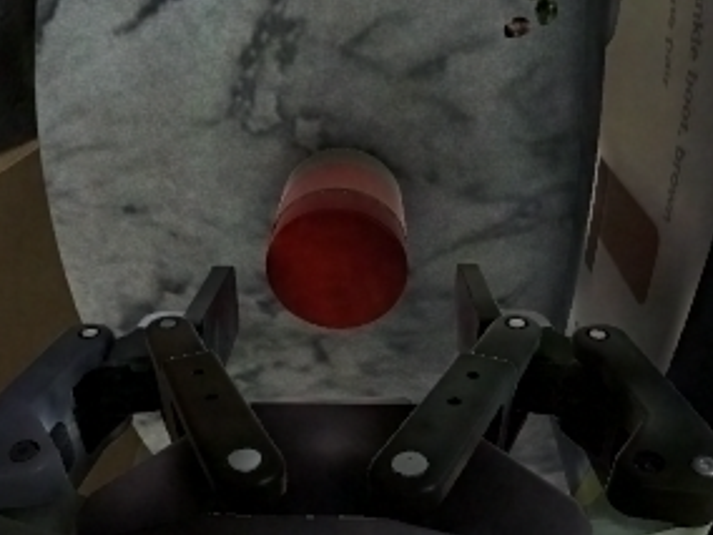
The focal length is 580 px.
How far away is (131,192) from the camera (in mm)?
220

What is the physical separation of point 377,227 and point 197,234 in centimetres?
9.6

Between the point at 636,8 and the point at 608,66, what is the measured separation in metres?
0.029

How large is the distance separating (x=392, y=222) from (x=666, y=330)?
8.5cm

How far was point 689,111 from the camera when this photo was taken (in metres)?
0.116

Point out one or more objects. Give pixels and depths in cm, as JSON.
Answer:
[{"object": "small red lidded jar", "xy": [357, 172], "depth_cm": 18.8}]

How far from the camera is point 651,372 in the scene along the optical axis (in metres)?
0.109

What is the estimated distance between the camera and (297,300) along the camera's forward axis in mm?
180

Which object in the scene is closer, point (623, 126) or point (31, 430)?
point (31, 430)

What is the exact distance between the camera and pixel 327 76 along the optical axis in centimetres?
19.4

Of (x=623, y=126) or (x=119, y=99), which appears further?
(x=119, y=99)

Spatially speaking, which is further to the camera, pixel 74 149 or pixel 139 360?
pixel 74 149

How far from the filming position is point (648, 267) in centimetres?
14.5

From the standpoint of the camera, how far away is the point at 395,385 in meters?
0.273

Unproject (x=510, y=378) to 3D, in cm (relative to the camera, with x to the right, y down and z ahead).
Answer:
(3.0, 2.2, 10.9)

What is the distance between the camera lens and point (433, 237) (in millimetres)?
228

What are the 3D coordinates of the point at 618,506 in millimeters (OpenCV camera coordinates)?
(43, 41, 85)

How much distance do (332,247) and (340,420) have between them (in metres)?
0.073
